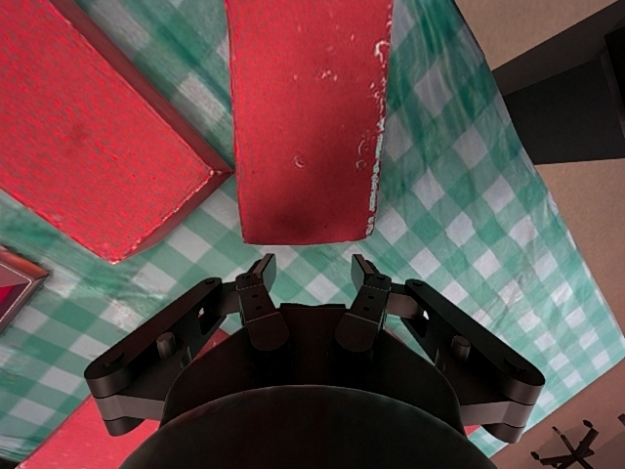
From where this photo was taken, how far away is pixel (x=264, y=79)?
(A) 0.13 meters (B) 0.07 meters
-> A
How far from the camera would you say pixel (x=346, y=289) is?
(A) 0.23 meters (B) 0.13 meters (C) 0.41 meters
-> A
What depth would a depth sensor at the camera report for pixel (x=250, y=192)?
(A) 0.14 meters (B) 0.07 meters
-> A
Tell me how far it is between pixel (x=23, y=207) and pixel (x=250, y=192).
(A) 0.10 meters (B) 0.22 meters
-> B
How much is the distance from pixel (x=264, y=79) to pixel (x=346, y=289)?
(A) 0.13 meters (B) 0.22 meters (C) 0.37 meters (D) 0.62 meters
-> B
